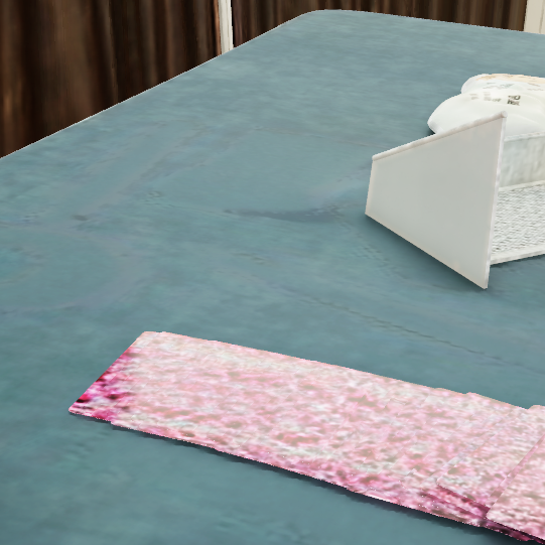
<question>which one is more distant the pink speckled strip near column 278, row 414 or the spot at pixel column 461, row 221</question>
<answer>The spot at pixel column 461, row 221 is further.</answer>
<question>which one is more distant the spot at pixel column 122, row 169 or the spot at pixel column 422, row 469</question>
<answer>The spot at pixel column 122, row 169 is further.</answer>
<question>which one is more distant the spot at pixel column 370, row 359 or the spot at pixel column 209, row 468</question>
<answer>The spot at pixel column 370, row 359 is further.</answer>
<question>which one is more distant the spot at pixel column 336, row 523 or the spot at pixel column 36, row 132</question>
<answer>The spot at pixel column 36, row 132 is further.</answer>
<question>how far away is the pink patterned strip near column 395, row 467 from the camera in this shot</question>
<answer>Roughly 48.1 centimeters.</answer>
<question>Any idea how far the pink speckled strip near column 278, row 414 is from the pink patterned strip near column 395, row 467?</question>
<answer>They're about 6.3 centimeters apart.</answer>
